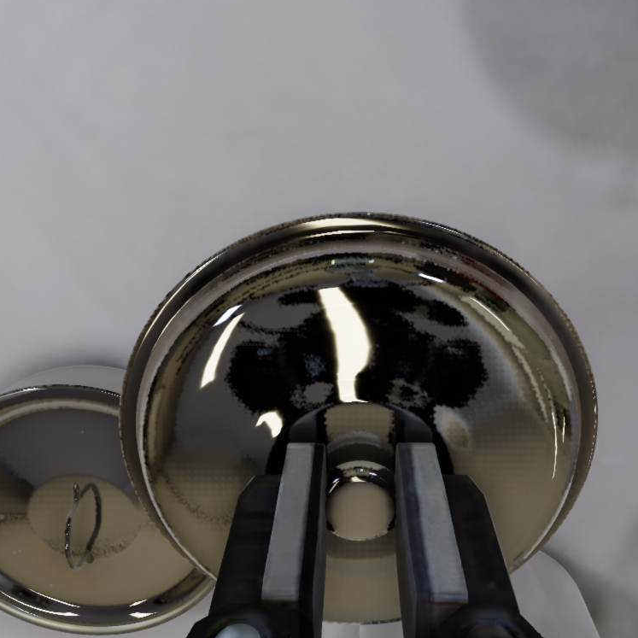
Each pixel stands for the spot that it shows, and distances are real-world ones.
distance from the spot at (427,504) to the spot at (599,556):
0.195 m.
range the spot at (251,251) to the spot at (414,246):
0.029 m.
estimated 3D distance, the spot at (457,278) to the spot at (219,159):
0.109 m.
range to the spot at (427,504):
0.097 m.
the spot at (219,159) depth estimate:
0.197 m.
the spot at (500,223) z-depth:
0.202 m.
